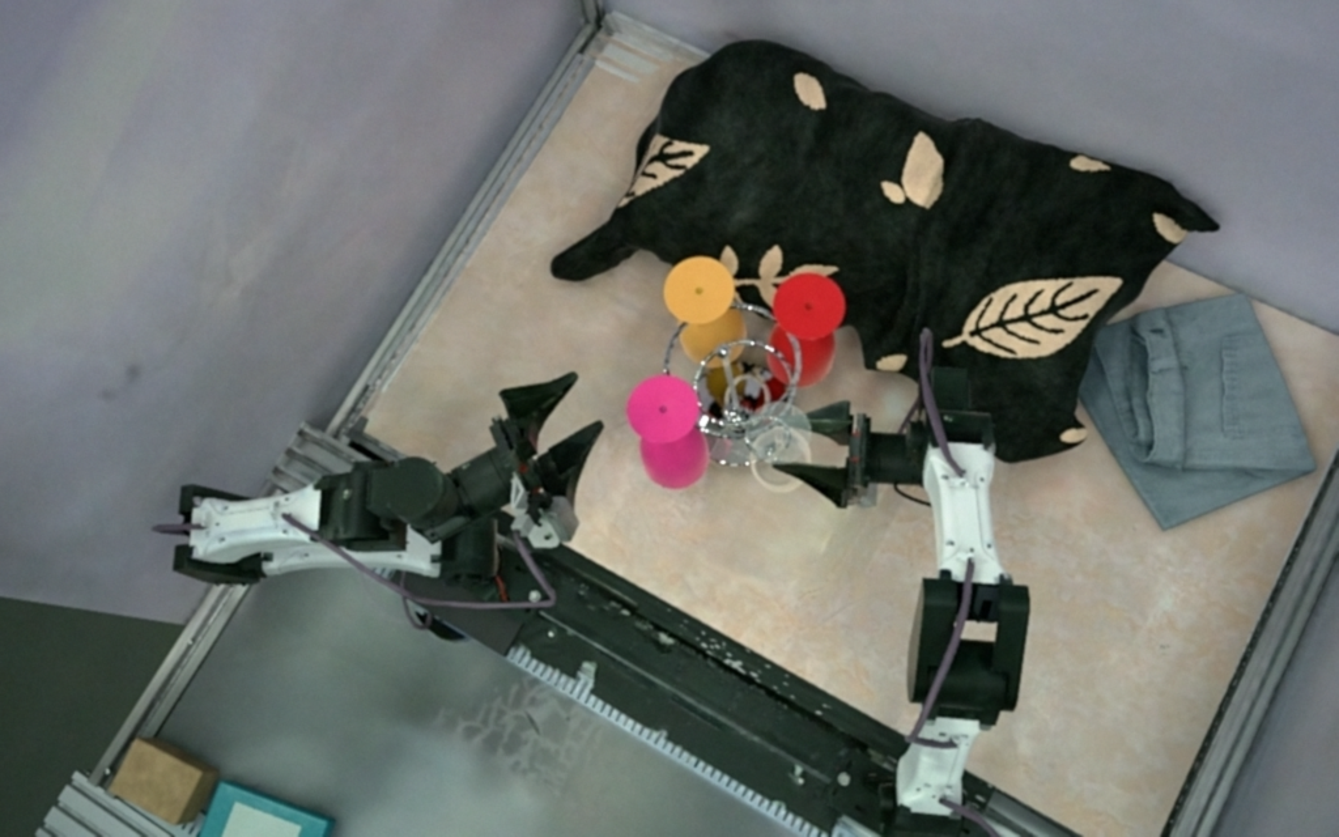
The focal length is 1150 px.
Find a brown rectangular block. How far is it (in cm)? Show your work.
Position in the image: (160, 768)
Endpoints: (124, 760), (204, 801)
Span in the image = √((204 − 124)² + (801 − 760)²) = 90 px
True span ≈ 10.8 cm
Depth = focal length × true span / span in the image = 1150 × 10.8 / 90 = 138.0 cm
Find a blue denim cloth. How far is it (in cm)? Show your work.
Position in the image: (1201, 409)
Endpoints: (1150, 310), (1227, 506)
Span in the image = √((1227 − 1150)² + (506 − 310)²) = 211 px
True span ≈ 25.7 cm
Depth = focal length × true span / span in the image = 1150 × 25.7 / 211 = 140.1 cm
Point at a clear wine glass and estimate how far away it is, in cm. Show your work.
Position in the image: (789, 440)
Endpoints: (750, 447), (809, 447)
Span in the image = 809 − 750 = 59 px
True span ≈ 6.2 cm
Depth = focal length × true span / span in the image = 1150 × 6.2 / 59 = 120.8 cm
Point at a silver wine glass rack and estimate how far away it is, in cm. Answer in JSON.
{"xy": [739, 383], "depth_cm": 148.5}
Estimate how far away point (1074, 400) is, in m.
1.33
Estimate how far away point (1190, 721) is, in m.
1.34
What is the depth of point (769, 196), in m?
1.37
